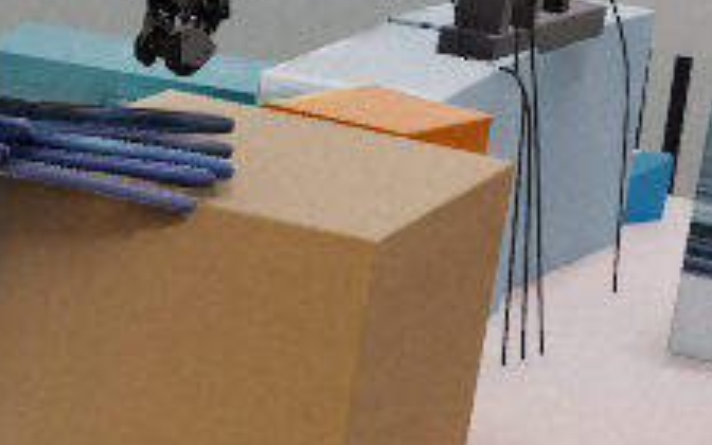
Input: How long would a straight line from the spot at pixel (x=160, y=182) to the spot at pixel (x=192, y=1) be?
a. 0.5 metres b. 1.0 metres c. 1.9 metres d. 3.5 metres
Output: b
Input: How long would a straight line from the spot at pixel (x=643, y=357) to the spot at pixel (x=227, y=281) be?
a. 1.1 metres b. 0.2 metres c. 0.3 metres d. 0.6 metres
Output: a
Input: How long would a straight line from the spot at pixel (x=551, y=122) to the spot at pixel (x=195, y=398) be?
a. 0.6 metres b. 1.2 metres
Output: b
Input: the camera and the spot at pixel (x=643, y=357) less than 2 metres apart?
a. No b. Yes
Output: a
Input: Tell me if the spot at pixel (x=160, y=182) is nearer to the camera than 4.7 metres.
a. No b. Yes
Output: b
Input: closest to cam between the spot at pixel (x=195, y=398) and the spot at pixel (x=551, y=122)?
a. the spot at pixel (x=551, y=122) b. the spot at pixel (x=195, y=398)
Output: b
